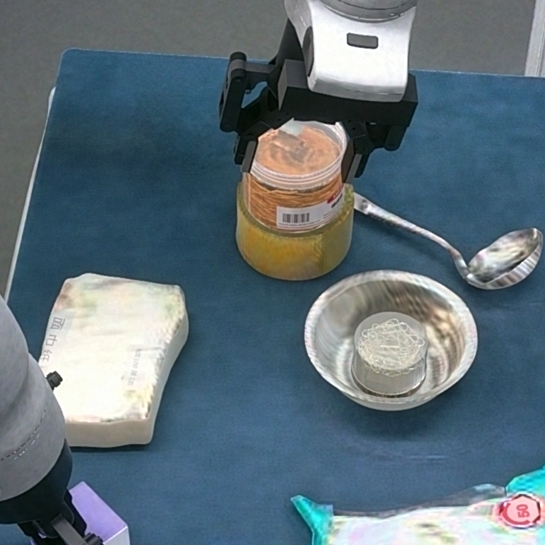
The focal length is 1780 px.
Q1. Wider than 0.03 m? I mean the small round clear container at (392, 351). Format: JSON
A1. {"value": true}

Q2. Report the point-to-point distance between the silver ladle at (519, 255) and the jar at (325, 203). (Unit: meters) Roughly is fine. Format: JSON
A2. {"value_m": 0.2}

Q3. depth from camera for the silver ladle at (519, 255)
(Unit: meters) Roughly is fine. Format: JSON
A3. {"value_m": 1.5}

